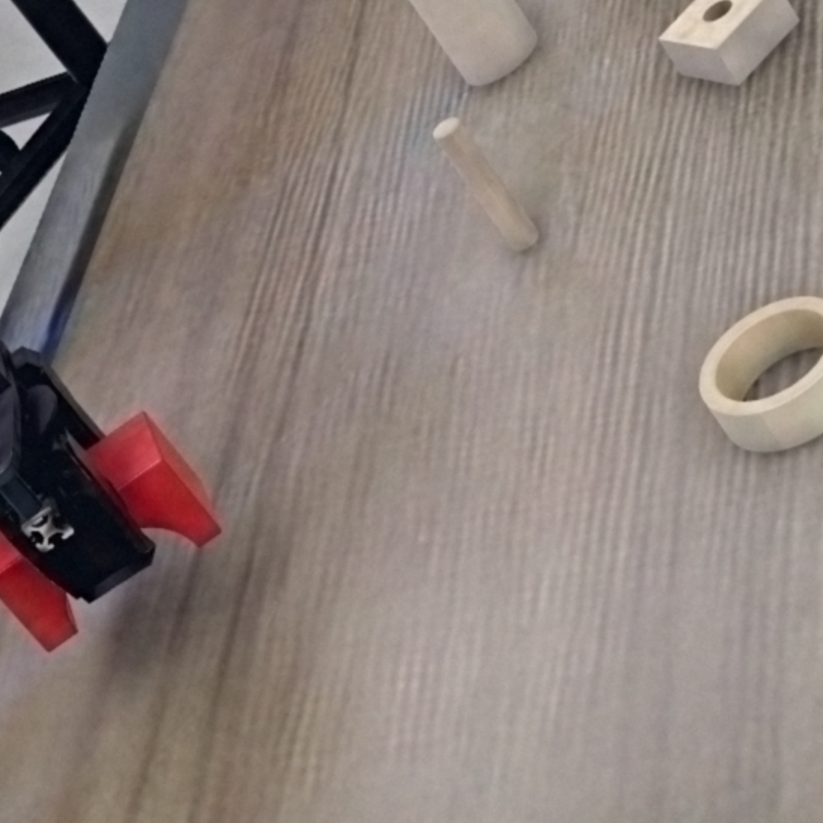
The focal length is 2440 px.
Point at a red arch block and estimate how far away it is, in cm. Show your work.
Pixel: (142, 470)
Endpoints: (117, 428), (200, 545)
Apparent span = sqrt((200 - 117)^2 + (545 - 428)^2) = 143 px
Physical span ≈ 4.1 cm
Depth = focal length * physical span / apparent span = 2440 * 4.1 / 143 = 70.0 cm
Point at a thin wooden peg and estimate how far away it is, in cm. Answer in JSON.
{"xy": [485, 190], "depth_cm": 73.1}
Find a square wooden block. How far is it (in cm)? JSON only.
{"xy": [728, 30], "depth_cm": 73.3}
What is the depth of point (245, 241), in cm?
85.6
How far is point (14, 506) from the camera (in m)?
0.62
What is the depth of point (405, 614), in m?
0.65
